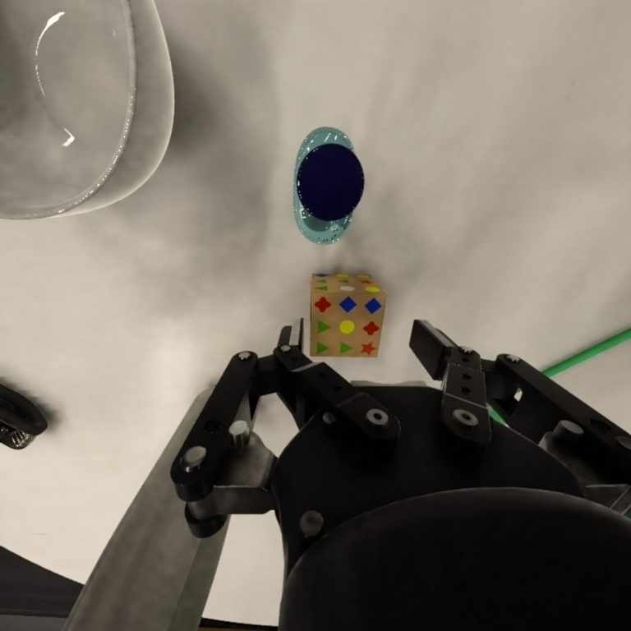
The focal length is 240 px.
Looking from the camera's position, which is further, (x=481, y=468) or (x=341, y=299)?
(x=341, y=299)

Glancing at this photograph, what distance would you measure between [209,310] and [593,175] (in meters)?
0.338

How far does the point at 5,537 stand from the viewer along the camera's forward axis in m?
0.379

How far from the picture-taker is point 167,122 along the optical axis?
125 mm

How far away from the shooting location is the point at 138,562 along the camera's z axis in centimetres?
12.4

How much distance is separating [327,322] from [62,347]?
0.902ft

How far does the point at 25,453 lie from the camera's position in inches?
11.82

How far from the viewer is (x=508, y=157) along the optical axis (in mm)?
179

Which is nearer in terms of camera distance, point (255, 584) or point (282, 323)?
point (282, 323)

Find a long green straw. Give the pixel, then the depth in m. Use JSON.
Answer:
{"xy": [552, 372], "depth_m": 0.253}

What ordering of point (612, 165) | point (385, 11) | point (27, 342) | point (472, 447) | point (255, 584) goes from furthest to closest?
point (255, 584) > point (27, 342) > point (612, 165) > point (385, 11) > point (472, 447)

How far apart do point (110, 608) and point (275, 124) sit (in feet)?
0.944

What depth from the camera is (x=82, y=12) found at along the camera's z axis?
13.8 centimetres

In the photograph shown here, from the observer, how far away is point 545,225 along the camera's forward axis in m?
0.199

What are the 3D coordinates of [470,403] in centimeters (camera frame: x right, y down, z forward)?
(5.0, 2.8, 7.7)

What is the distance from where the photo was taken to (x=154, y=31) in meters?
0.102

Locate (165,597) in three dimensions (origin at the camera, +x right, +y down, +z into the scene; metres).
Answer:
(-0.075, 0.142, 0.119)

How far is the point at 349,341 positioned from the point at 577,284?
0.228m

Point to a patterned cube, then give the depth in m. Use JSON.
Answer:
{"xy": [360, 313], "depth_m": 0.170}
